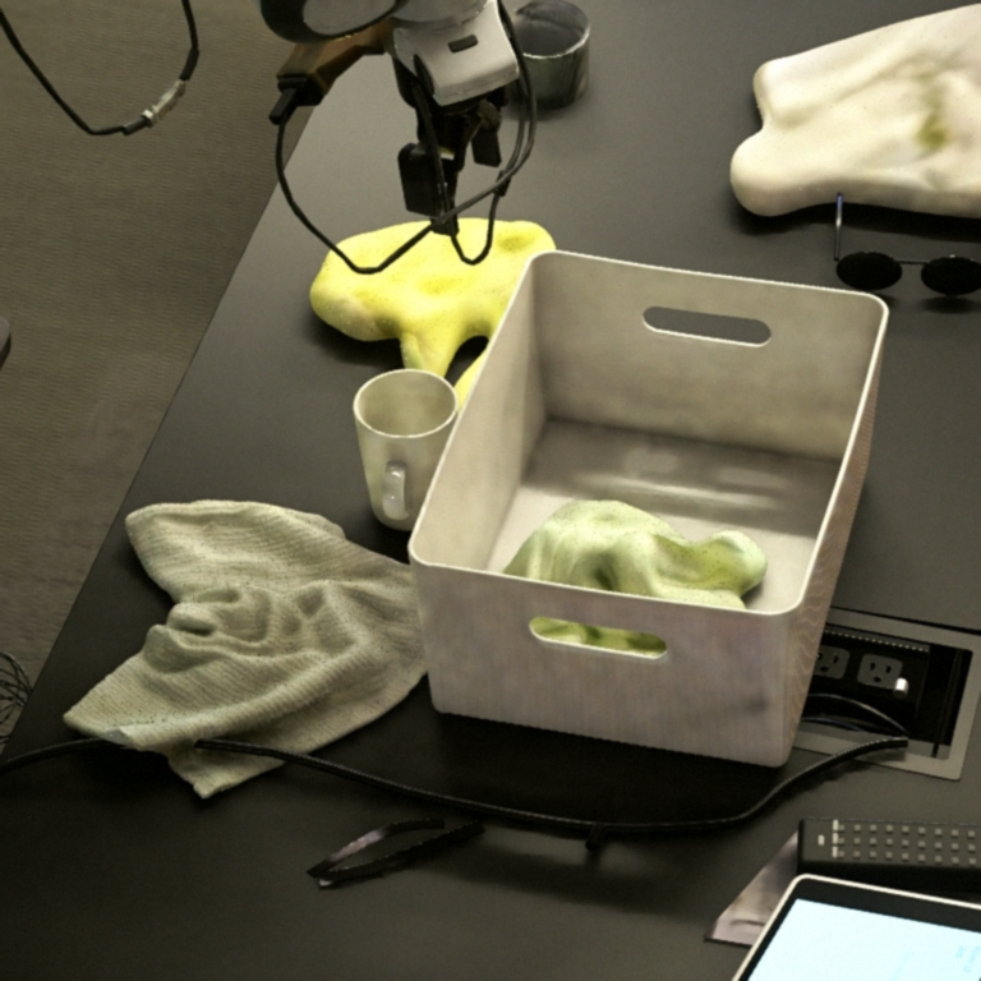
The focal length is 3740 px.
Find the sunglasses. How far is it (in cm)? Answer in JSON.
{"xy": [959, 275], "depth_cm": 315.3}
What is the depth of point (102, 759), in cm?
276.6
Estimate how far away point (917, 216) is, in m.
3.256
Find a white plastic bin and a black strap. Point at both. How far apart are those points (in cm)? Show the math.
White plastic bin: at (599, 374), depth ≈ 301.1 cm
Black strap: at (374, 867), depth ≈ 267.8 cm
Difference across the image ≈ 40.2 cm
Depth difference = 301.1 - 267.8 = 33.3 cm
Straight-line distance = √(difference across the image² + depth difference²) = √(40.2² + 33.3²) = 52.2 cm
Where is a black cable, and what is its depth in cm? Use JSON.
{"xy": [422, 795], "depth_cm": 272.6}
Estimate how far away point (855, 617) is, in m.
2.872
